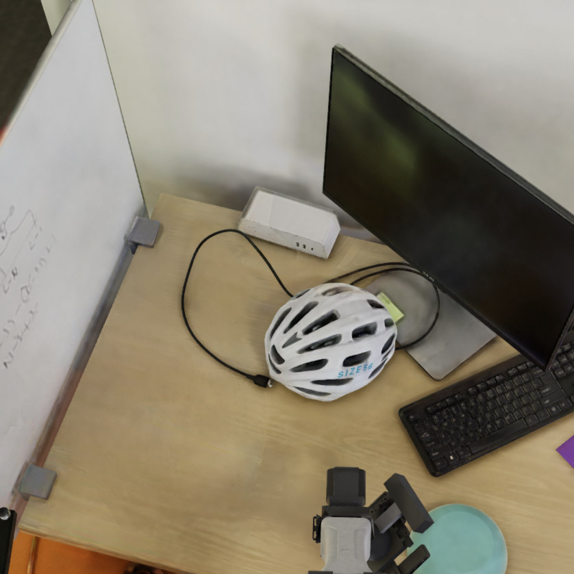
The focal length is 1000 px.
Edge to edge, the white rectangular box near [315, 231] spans 0.10 m.
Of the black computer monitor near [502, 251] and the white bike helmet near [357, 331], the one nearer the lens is the black computer monitor.
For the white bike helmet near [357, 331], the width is 0.22 m.
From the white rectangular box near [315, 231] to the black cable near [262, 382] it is 0.32 m.
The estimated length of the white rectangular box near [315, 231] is 0.19 m.
